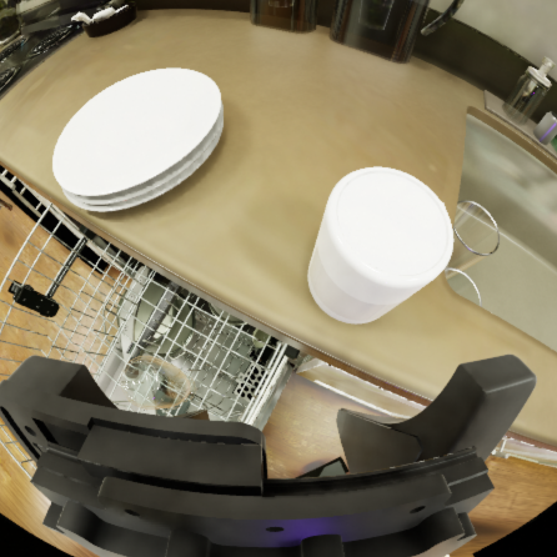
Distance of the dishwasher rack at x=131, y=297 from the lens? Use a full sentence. The z-distance from the camera to the dishwasher rack at x=131, y=297 is 589 mm.
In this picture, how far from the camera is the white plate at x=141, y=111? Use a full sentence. The depth of the white plate at x=141, y=111 is 278 mm.
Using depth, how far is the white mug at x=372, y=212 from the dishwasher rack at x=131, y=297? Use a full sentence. The distance from the white mug at x=372, y=212 to the dishwasher rack at x=131, y=297 is 582 mm.
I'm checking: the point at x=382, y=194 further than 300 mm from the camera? No
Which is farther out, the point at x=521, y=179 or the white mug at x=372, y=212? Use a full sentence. Of the point at x=521, y=179 and the white mug at x=372, y=212, the more remote from the camera is the point at x=521, y=179.
